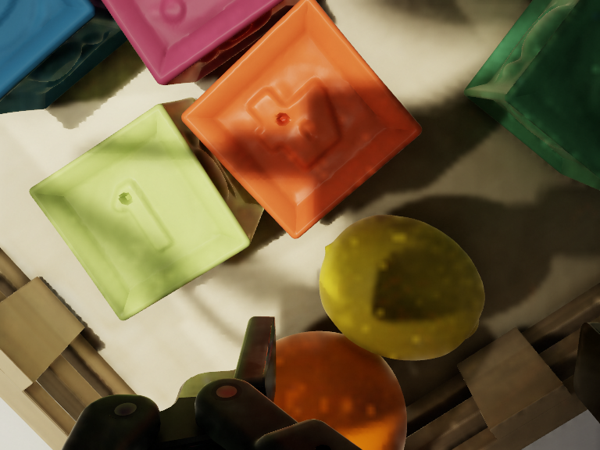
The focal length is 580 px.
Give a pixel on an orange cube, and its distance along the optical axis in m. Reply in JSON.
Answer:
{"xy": [330, 139], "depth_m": 0.181}

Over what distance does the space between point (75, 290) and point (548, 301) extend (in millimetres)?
204

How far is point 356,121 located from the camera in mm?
180

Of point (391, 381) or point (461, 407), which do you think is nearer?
point (391, 381)

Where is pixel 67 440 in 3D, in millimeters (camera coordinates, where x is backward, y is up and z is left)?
(-97, -36, 39)

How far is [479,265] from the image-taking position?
0.24m

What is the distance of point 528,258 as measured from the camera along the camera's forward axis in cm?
24.1

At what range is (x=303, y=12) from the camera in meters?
0.17

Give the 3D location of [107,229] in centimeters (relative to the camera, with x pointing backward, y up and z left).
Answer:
(-19.2, -0.1, 6.4)

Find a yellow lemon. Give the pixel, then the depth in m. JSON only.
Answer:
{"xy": [423, 280], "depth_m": 0.191}

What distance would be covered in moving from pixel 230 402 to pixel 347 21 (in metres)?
0.16

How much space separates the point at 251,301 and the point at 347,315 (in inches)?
2.41

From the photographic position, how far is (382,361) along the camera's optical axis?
0.709 feet

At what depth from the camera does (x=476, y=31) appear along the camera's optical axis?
219 millimetres

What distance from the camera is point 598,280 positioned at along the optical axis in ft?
0.80

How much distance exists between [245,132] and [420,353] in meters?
0.10

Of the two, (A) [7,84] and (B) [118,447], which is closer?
(B) [118,447]

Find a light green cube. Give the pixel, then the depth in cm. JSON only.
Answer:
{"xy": [152, 242], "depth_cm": 19.0}

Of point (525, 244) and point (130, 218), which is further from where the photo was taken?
point (525, 244)

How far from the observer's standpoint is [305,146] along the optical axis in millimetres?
181
